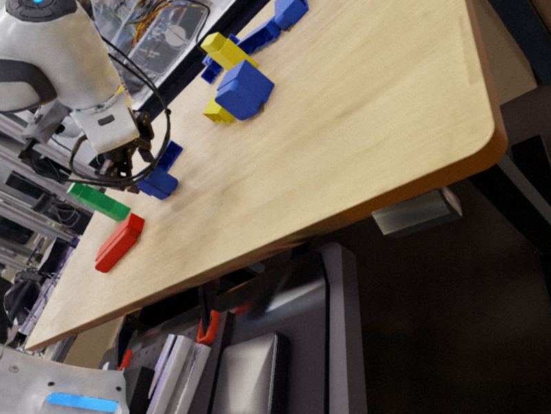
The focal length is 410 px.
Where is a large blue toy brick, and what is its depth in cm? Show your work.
Pixel: (243, 90)
Edge pixels: (227, 111), (259, 70)
Size in pixels = sqrt((259 - 227)^2 + (111 - 70)^2) = 52 px
True size ≈ 8.4 cm
Depth = focal length * true size / size in pixels = 410 * 8.4 / 52 = 66.2 cm
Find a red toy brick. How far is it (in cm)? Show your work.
Pixel: (119, 238)
Edge pixels: (96, 269), (142, 218)
Size in pixels = sqrt((142 - 96)^2 + (269 - 218)^2) = 69 px
True size ≈ 13.8 cm
Depth = focal length * true size / size in pixels = 410 * 13.8 / 69 = 82.0 cm
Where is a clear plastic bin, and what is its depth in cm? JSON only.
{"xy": [169, 15], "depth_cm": 134.1}
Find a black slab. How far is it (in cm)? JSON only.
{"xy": [255, 406], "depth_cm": 39.5}
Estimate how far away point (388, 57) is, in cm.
43.6
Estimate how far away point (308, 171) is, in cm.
44.0
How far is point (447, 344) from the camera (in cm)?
104.2
